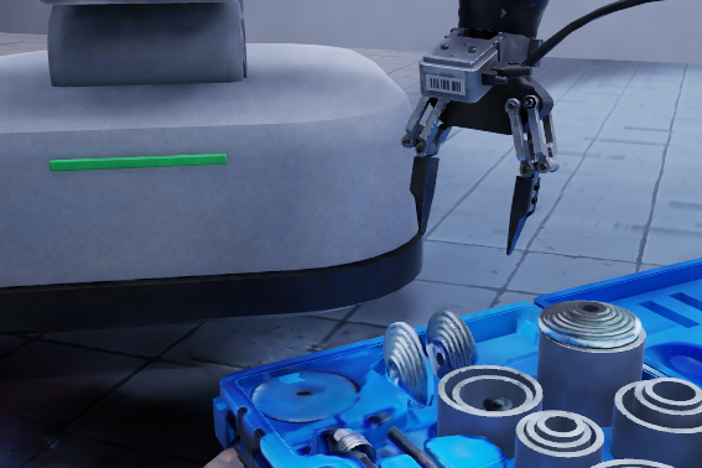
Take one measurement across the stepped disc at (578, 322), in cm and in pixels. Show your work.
Actual size ≈ 8.5 cm
Edge pixels: (538, 319), (641, 328)
Apparent size = sqrt((641 - 538)^2 + (328 - 319)^2) = 103 px
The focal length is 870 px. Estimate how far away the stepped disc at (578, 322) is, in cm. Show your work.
Distance from the camera = focal length * actual size / apparent size = 870 * 8.5 / 103 = 71.8 cm
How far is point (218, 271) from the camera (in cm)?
85.6
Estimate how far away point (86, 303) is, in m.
0.842
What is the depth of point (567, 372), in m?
0.721
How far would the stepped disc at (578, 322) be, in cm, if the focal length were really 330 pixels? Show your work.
Distance from the camera = focal length * actual size / apparent size = 330 * 8.5 / 103 = 27.2 cm
